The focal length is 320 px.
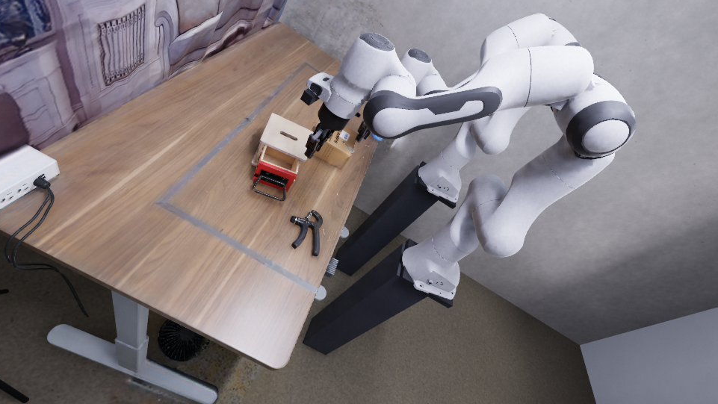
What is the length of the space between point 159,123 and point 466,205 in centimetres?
92.8

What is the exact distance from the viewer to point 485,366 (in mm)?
2132

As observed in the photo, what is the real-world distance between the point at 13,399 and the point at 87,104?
106.8 cm

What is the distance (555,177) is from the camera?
71.0cm

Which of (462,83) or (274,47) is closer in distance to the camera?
(462,83)

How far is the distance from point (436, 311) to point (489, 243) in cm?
156.7

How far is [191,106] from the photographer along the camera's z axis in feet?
3.360

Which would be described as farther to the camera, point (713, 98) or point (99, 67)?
point (713, 98)

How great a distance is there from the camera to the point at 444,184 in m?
1.384

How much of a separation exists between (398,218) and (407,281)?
57.3 centimetres

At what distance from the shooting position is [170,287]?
0.695 metres

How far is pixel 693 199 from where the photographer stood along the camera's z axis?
172.3 cm

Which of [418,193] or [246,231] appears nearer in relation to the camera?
[246,231]

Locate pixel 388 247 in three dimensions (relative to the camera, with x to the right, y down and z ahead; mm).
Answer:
(217, 334, 2325)

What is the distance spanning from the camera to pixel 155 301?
0.666 metres

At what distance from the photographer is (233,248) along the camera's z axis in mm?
819

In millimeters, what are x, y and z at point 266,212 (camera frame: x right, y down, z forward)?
(-275, 31, 932)
